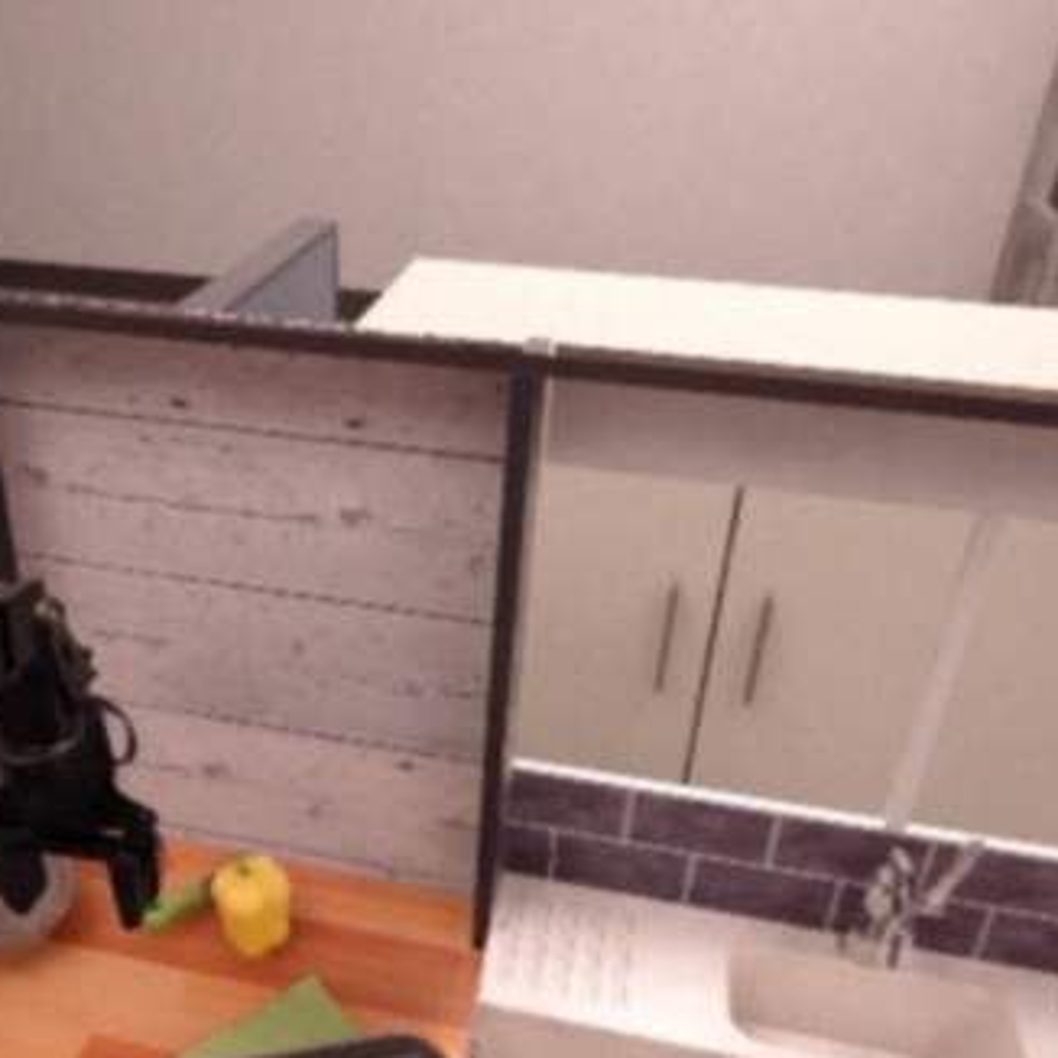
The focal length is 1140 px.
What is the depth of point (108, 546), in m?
0.726
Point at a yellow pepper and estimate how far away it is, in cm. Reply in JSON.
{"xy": [238, 884], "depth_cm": 72.9}
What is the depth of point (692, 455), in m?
0.613
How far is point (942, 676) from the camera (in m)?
0.641
